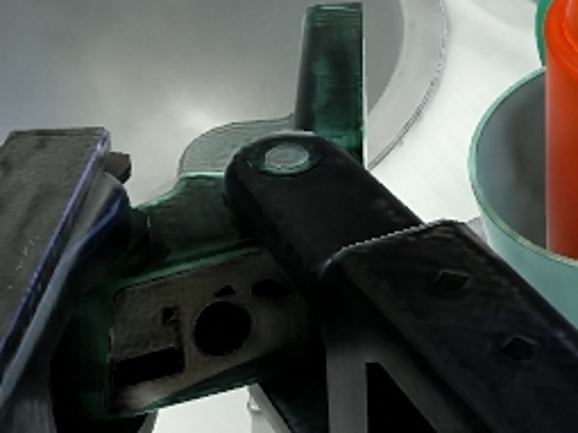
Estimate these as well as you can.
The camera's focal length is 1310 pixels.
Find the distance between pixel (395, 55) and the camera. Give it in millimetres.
372
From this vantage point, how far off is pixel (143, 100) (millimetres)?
432
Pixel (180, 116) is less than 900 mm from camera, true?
yes
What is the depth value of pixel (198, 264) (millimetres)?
120
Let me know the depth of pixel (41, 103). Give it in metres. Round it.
0.42
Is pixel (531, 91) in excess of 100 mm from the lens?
yes
